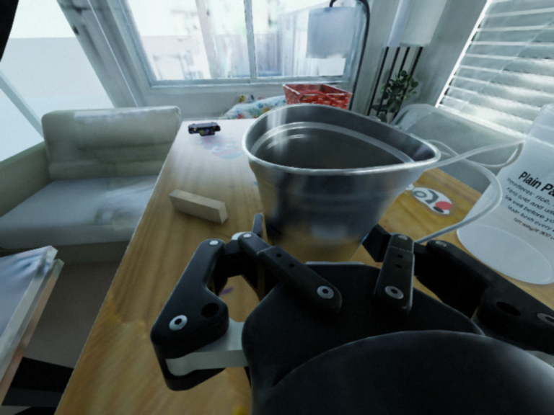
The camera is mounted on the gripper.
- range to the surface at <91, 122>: 1332 mm.
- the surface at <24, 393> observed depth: 542 mm.
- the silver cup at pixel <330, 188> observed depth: 70 mm.
